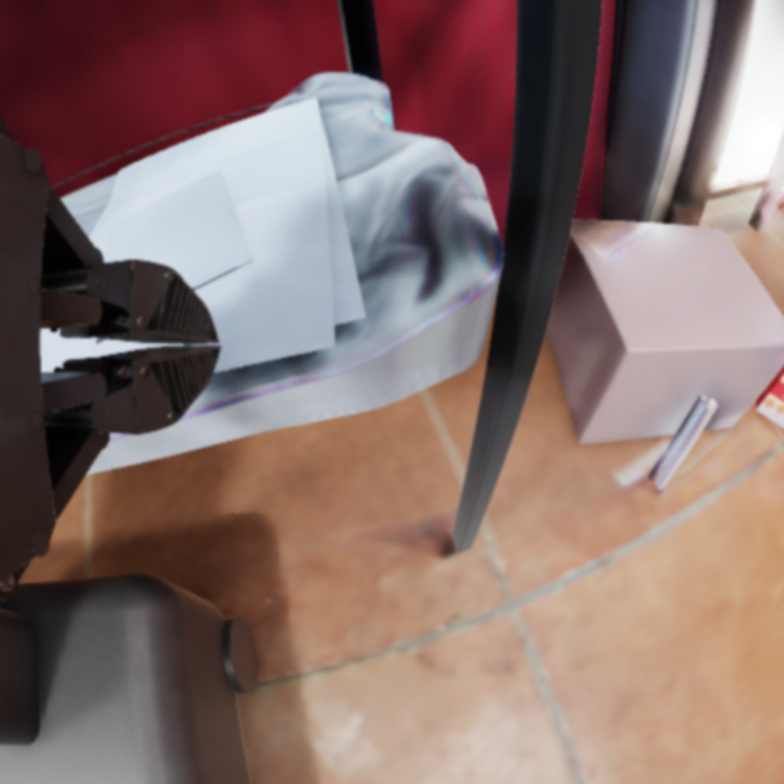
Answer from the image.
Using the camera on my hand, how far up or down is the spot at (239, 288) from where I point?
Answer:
Estimate: 29 mm up.
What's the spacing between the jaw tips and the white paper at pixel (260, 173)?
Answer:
The white paper at pixel (260, 173) is 193 mm away.
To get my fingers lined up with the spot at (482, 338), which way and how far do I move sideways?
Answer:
127 mm to the right, roughly.
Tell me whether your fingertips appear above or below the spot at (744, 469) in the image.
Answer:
In the image, the fingertips are above the spot at (744, 469).
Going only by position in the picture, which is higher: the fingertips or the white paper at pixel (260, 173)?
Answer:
In the picture, the white paper at pixel (260, 173) appears higher than the fingertips.
